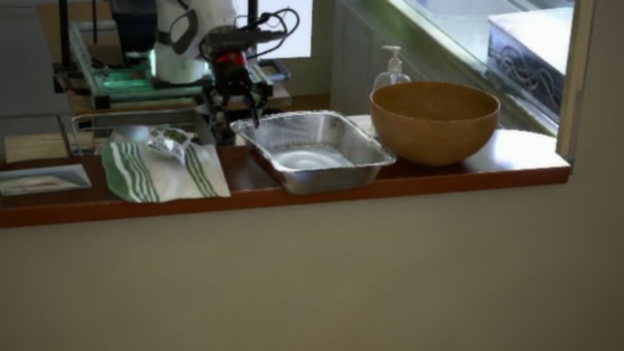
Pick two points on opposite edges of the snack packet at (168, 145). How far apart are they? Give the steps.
True size ≈ 8.3 cm
Opposite edges: (146, 139), (184, 149)
Size in the image = √((184 − 146)² + (149 − 139)²) = 39 px
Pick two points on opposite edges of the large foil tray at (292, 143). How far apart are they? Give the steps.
True size ≈ 26.8 cm
Opposite edges: (251, 158), (378, 143)
Size in the image = √((378 − 251)² + (158 − 143)²) = 128 px
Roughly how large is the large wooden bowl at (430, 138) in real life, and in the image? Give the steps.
True size ≈ 25.8 cm
Opposite edges: (373, 123), (497, 123)
Size in the image = 497 − 373 = 124 px
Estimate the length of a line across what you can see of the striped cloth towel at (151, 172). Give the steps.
True size ≈ 23.8 cm
Opposite edges: (106, 172), (223, 172)
Size in the image = 223 − 106 = 117 px
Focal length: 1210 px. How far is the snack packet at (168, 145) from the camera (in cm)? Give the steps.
Depth = focal length × true size ÷ size in the image = 1210 × 8.3 ÷ 39 = 257.5 cm
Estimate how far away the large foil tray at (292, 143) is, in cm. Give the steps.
Depth = focal length × true size ÷ size in the image = 1210 × 26.8 ÷ 128 = 253.3 cm
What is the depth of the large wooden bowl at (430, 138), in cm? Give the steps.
Depth = focal length × true size ÷ size in the image = 1210 × 25.8 ÷ 124 = 251.8 cm
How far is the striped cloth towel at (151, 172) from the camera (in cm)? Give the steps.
Depth = focal length × true size ÷ size in the image = 1210 × 23.8 ÷ 117 = 246.1 cm
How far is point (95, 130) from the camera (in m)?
2.915
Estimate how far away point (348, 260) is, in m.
2.612
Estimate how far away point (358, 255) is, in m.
2.613
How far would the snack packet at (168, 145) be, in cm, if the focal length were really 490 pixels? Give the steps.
Depth = focal length × true size ÷ size in the image = 490 × 8.3 ÷ 39 = 104.3 cm
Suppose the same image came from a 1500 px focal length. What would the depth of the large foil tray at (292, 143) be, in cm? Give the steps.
Depth = focal length × true size ÷ size in the image = 1500 × 26.8 ÷ 128 = 314.1 cm
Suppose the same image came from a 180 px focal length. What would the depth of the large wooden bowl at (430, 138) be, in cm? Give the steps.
Depth = focal length × true size ÷ size in the image = 180 × 25.8 ÷ 124 = 37.5 cm
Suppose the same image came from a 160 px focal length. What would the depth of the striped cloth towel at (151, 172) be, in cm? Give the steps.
Depth = focal length × true size ÷ size in the image = 160 × 23.8 ÷ 117 = 32.5 cm
